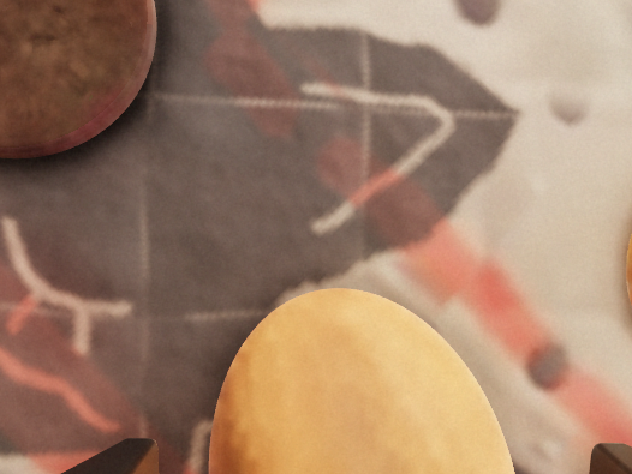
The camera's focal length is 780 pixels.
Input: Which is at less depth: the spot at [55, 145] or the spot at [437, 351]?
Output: The spot at [437, 351].
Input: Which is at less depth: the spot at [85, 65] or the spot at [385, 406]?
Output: The spot at [385, 406].
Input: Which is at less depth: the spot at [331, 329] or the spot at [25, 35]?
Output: The spot at [331, 329].
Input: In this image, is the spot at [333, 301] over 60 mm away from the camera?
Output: Yep.
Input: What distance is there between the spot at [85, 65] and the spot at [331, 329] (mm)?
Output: Approx. 60 mm.
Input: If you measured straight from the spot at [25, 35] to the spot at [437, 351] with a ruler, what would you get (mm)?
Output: Approx. 81 mm.
